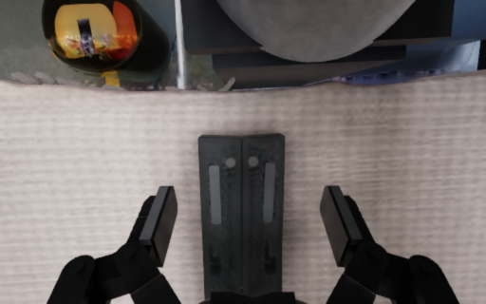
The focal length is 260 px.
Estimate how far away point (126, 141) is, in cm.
19.1
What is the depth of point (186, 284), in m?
0.215
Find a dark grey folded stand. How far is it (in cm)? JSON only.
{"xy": [258, 188], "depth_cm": 18.3}
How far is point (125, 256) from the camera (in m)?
0.103
